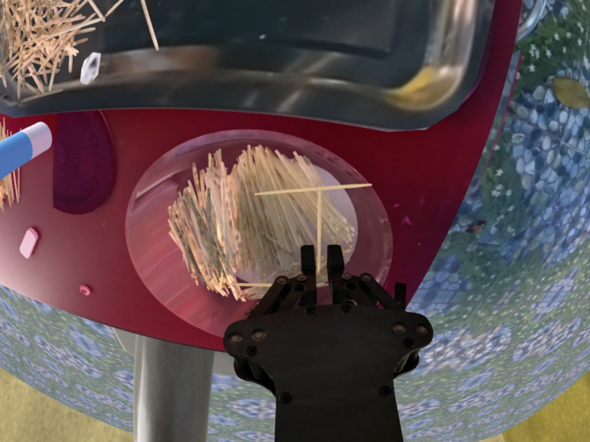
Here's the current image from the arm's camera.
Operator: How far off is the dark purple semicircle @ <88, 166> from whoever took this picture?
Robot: 14.8 centimetres.
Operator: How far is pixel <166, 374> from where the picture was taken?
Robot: 43.8 centimetres.
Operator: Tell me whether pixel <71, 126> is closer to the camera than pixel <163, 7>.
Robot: Nope.
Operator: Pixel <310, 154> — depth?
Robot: 13.7 centimetres.
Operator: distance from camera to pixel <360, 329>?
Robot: 11.2 centimetres.
